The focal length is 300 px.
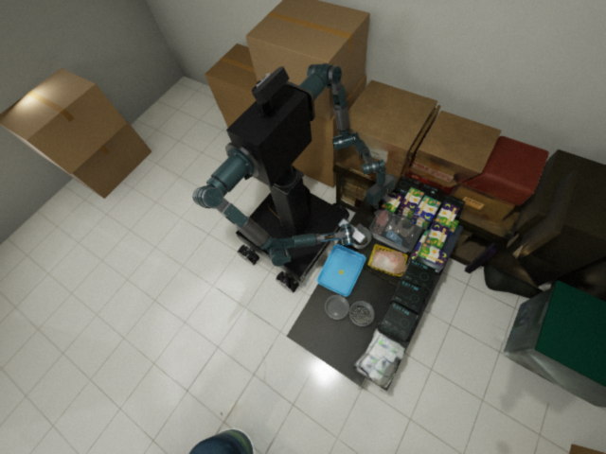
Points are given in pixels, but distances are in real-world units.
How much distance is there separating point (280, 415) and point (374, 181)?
60.04 inches

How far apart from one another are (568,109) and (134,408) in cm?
298.5

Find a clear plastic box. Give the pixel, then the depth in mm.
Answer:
[405,245], 1685 mm

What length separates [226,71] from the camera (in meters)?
2.237

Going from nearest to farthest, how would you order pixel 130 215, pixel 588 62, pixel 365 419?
1. pixel 588 62
2. pixel 365 419
3. pixel 130 215

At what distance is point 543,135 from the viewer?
5.643ft

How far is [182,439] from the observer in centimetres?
181.0

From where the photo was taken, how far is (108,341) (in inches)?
83.17

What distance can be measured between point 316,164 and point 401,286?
4.042 ft

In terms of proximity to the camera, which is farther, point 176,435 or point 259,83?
point 176,435

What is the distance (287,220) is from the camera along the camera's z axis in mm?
1861

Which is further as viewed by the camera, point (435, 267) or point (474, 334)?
point (474, 334)

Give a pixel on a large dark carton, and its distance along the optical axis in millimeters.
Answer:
(558, 210), 1369 millimeters

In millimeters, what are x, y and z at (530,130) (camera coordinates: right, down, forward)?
(1299, -548, 1737)

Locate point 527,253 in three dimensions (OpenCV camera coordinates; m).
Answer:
(1.111, 0.129, 1.504)

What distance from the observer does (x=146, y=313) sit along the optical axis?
2.177m

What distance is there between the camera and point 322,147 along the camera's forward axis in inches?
82.37

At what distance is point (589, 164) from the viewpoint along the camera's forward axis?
156.9 centimetres

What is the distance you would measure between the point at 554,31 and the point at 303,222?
4.928 feet

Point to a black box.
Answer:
(422, 273)

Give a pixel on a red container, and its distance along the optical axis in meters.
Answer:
[503,180], 1.443 meters
